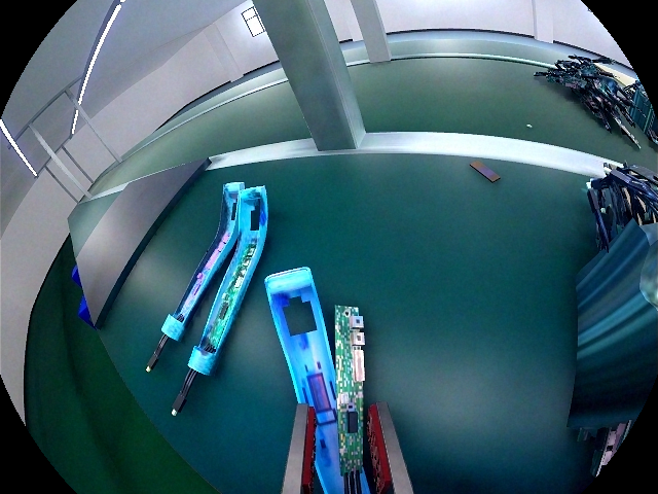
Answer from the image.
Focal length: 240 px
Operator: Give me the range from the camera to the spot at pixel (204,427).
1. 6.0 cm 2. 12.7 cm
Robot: 2
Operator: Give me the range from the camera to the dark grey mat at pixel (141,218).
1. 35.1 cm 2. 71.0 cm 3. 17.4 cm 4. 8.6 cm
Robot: 1
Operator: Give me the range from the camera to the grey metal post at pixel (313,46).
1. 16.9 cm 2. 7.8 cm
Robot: 1
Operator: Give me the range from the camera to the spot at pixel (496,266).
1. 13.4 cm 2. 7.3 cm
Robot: 1
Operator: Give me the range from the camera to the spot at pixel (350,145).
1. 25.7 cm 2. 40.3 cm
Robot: 1
